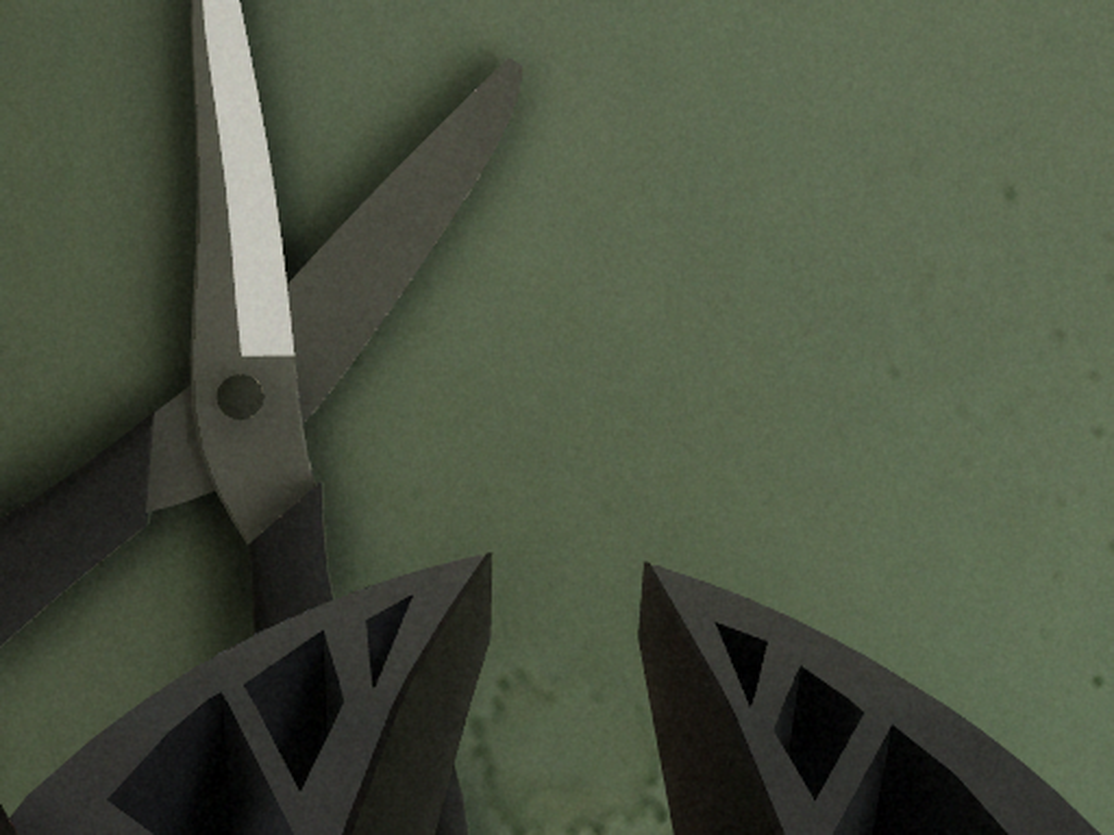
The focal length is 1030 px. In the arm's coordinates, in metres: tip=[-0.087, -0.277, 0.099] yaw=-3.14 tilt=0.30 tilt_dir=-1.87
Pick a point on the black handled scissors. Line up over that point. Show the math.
Black handled scissors: pixel (286, 329)
Going straight down, the gripper lands at: (524, 533)
Offset right in the picture ~ -0.044 m
Offset up in the picture ~ 0.036 m
Picture right, in the arm's axes = (cos(yaw), sin(yaw)) = (cos(-3.14), sin(-3.14)) = (-1.000, -0.002)
Picture up, in the arm's axes = (-sin(yaw), cos(yaw)) = (0.002, -1.000)
Move = offset right * picture right + offset up * picture up = -0.044 * (-1.000, -0.002) + 0.036 * (0.002, -1.000) = (0.044, -0.036) m
Target = tip + move = (-0.087, -0.277) + (0.044, -0.036) = (-0.043, -0.313) m
Distance to move = sqrt(0.044**2 + (-0.036)**2) = 0.057 m
Already lined up (within 0.02 m)? 0.057 >= 0.02, so no
